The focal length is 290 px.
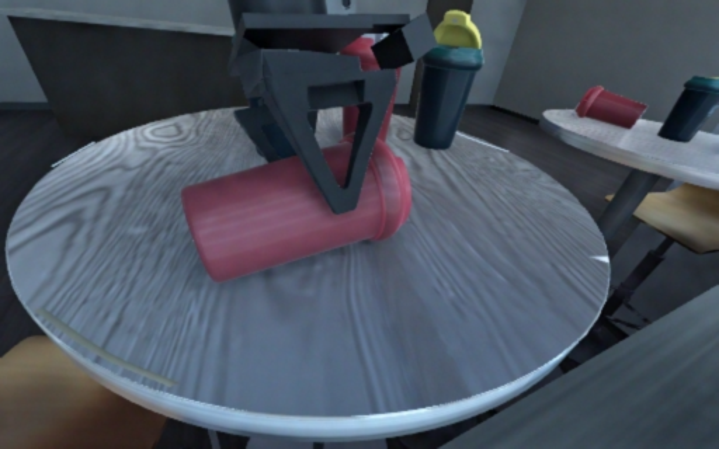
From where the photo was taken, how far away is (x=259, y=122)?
22.7 centimetres

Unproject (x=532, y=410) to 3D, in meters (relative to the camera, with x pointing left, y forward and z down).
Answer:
(-0.147, 0.245, 0.158)

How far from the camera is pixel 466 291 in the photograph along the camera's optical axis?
20.9cm

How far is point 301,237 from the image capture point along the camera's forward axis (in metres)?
0.178

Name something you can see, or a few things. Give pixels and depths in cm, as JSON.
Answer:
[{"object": "red cup", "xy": [598, 107], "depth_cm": 78.6}, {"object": "dark blue cup", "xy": [462, 66], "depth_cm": 37.5}]

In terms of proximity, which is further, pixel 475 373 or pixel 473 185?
pixel 473 185

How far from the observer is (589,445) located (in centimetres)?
22.8

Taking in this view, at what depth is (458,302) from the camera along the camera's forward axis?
0.655 feet

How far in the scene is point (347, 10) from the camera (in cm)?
77.7

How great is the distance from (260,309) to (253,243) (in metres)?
0.044

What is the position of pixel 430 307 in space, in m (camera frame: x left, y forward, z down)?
(-0.047, 0.193, 0.056)

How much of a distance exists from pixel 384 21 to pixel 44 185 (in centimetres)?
33.3

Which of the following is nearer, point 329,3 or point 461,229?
point 461,229

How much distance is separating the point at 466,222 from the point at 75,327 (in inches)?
11.74

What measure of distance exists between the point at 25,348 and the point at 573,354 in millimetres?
1921

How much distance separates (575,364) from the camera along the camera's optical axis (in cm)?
137.0

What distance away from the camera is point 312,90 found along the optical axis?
137 millimetres

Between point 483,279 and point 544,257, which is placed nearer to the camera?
point 483,279
